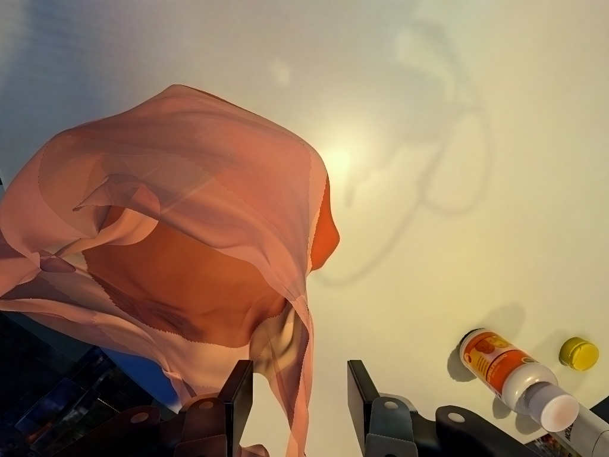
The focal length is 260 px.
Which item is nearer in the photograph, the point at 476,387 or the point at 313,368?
the point at 313,368

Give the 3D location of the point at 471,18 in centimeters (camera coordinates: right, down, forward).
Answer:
(16.4, -20.7, 25.4)

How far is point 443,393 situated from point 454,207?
241mm

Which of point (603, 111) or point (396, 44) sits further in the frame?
point (603, 111)

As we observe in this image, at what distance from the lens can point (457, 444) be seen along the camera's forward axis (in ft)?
0.238

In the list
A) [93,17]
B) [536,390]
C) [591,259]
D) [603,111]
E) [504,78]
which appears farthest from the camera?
[591,259]

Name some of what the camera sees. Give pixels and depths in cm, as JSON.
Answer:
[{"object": "red plastic bag", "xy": [84, 225], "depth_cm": 11.0}]

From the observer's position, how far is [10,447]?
34.3 cm

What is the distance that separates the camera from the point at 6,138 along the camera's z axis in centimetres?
22.4

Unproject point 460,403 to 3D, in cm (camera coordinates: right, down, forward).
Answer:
(20.6, 23.2, 34.2)

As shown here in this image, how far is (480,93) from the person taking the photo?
26.9cm

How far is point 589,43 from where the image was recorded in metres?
0.274

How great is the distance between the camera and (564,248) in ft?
1.043

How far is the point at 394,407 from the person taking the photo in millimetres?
83

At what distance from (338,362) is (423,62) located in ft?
1.103

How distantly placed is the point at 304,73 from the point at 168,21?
12.3 centimetres

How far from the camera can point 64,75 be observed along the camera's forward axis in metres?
0.221

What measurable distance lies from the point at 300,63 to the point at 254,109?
0.198ft
